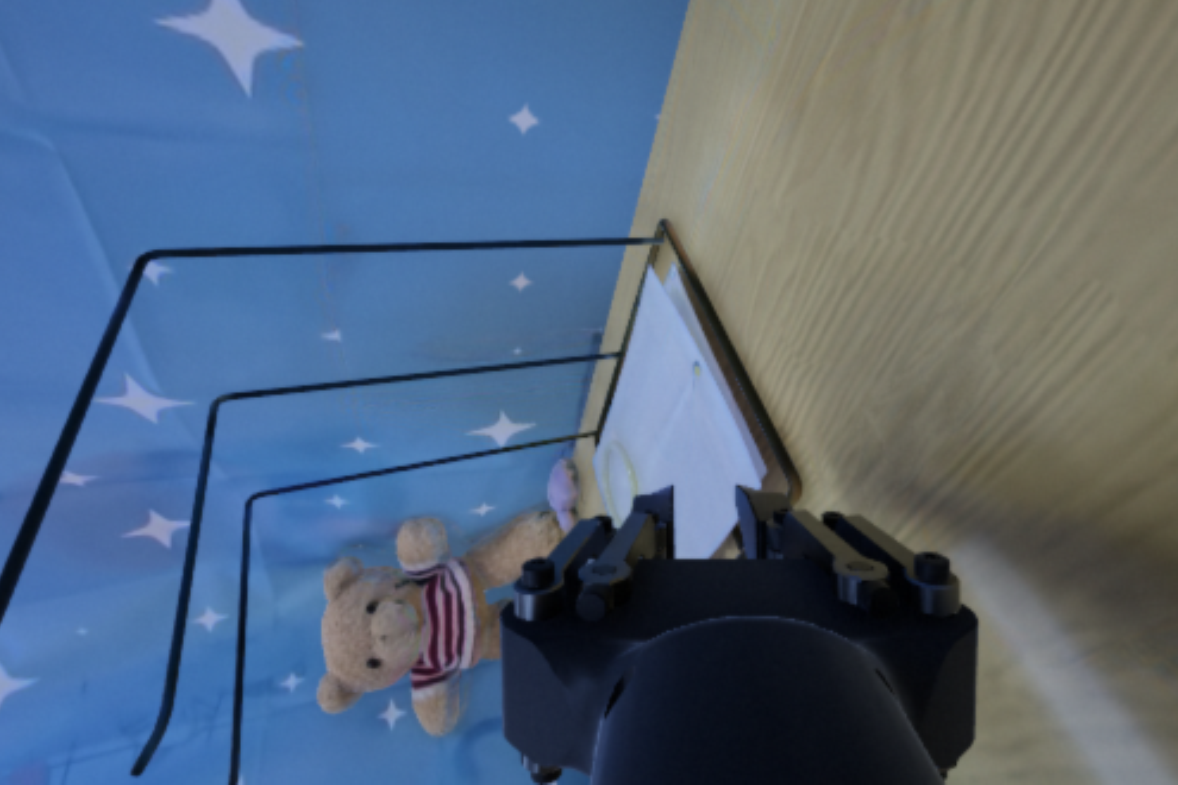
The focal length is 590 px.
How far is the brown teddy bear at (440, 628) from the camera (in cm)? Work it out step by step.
Real size ≈ 22.6 cm
Opposite edges: (434, 734), (446, 535)
Size in the image = √((446 − 434)² + (734 − 535)²) = 199 px
Depth = focal length × real size ÷ size in the image = 590 × 22.6 ÷ 199 = 67.0 cm
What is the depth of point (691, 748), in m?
0.065
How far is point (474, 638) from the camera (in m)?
0.700
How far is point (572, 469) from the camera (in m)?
0.657
